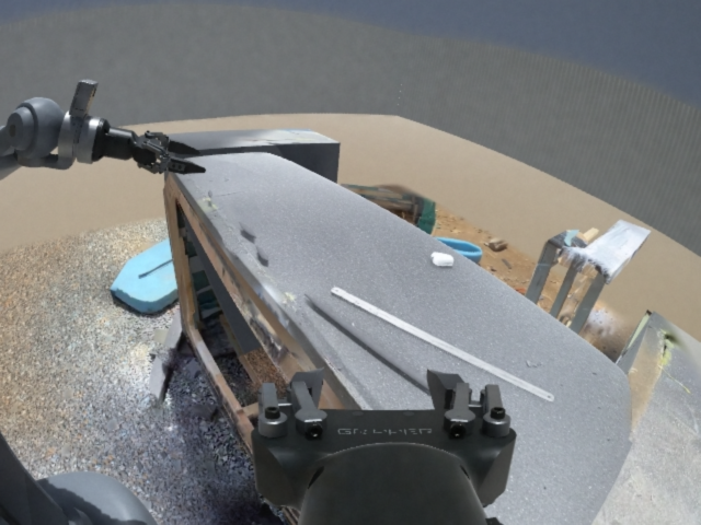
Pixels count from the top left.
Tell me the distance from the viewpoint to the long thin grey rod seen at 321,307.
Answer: ~0.421 metres
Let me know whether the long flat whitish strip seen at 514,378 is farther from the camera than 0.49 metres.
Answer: no
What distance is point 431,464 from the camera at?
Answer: ~0.074 metres
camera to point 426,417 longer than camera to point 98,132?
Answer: no
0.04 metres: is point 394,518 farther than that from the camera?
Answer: yes
